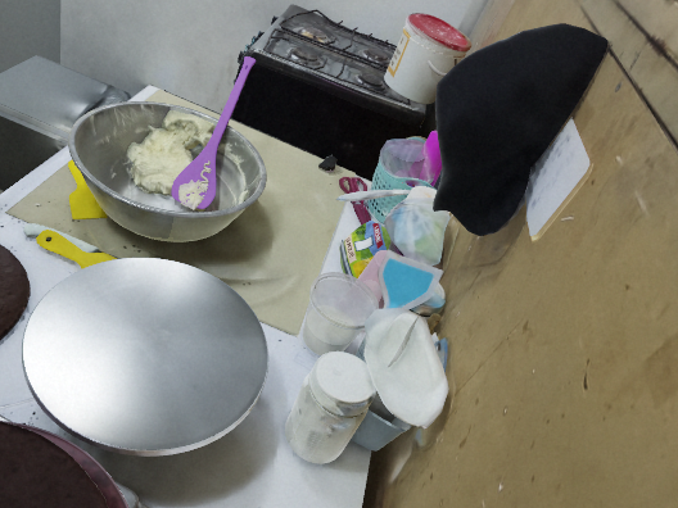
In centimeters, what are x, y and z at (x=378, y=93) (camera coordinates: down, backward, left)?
(-46.8, -161.0, -11.1)

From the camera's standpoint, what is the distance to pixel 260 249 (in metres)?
1.057

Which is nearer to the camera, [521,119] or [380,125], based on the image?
[521,119]

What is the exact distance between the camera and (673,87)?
1.711 feet

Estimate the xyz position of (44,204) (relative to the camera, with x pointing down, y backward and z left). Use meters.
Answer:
(-0.089, -0.939, 0.527)

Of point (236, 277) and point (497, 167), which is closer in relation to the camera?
point (497, 167)

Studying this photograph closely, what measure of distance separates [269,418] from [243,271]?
0.305 m

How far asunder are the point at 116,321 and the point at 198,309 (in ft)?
0.364

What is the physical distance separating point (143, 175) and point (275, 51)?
0.765m

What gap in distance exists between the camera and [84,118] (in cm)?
94.6

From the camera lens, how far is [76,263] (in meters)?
0.871

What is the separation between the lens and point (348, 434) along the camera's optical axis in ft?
2.354

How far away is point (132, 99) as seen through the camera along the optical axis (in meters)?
1.289

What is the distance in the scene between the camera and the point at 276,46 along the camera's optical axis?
1668mm

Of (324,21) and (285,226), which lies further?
(324,21)

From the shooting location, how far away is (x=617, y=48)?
0.685 m

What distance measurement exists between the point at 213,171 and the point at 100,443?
24.62 inches

